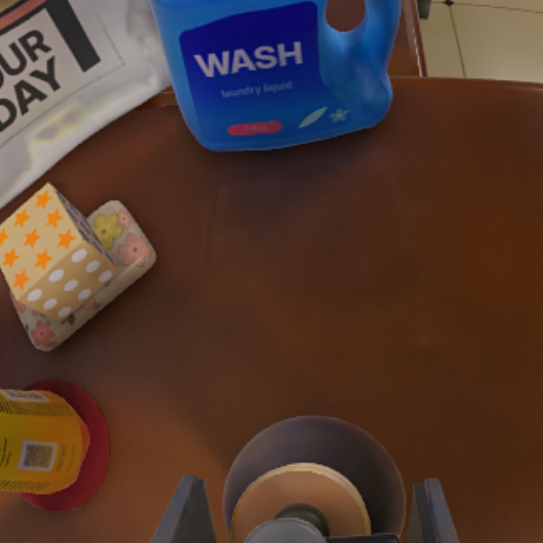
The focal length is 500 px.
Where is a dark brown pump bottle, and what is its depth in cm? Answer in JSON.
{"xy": [309, 460], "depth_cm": 16.6}
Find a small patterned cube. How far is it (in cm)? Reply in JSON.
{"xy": [44, 234], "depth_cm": 25.9}
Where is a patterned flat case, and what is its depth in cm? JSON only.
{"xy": [124, 254], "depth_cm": 31.3}
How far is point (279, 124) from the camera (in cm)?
32.3
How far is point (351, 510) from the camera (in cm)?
12.8
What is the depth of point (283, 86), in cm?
28.9
